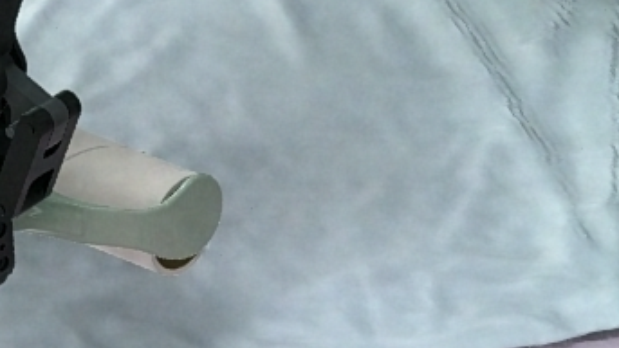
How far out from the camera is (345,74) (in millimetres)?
2524

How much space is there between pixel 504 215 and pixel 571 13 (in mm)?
180

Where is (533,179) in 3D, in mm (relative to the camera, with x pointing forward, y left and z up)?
(2434, -99, -2)

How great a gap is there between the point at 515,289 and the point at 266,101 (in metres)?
0.197

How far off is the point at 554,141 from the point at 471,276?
12.2cm

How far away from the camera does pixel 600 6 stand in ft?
8.445

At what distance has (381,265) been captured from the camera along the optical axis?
7.797 feet

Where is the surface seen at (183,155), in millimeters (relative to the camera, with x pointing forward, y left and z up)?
(2462, 56, 8)

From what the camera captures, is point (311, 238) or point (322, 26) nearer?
point (311, 238)

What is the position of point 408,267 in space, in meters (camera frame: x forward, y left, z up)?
(2.377, -0.043, -0.040)

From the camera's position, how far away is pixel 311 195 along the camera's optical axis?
242.9 centimetres

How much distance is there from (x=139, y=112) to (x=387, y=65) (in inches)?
4.74

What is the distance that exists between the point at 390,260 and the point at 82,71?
8.58 inches

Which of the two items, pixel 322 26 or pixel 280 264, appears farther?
pixel 322 26

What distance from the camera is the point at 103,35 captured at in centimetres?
255.9

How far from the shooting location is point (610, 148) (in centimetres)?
244.9

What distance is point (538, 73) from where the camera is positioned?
251.3 cm

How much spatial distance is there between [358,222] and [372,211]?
0.034 feet

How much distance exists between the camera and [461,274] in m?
2.371

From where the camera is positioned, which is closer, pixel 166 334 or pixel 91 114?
pixel 166 334

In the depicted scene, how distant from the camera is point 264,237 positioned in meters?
2.401
